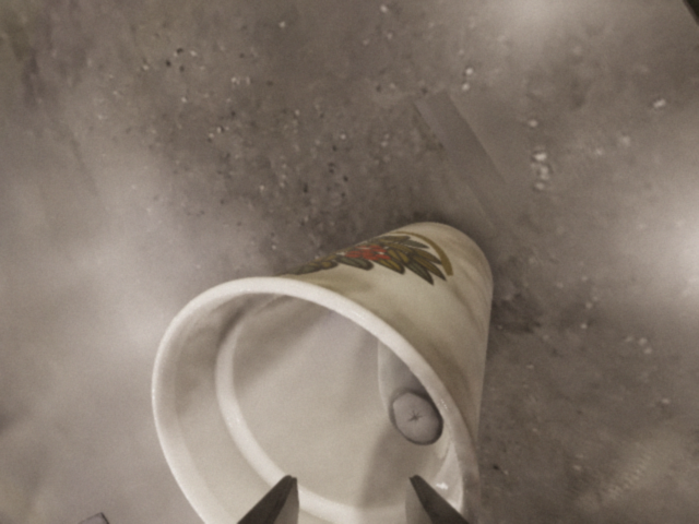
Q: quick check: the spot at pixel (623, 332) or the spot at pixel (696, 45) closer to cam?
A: The spot at pixel (696, 45).
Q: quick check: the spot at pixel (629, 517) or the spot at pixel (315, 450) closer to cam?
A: The spot at pixel (315, 450).
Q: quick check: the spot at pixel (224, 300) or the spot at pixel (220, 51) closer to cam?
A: The spot at pixel (224, 300).
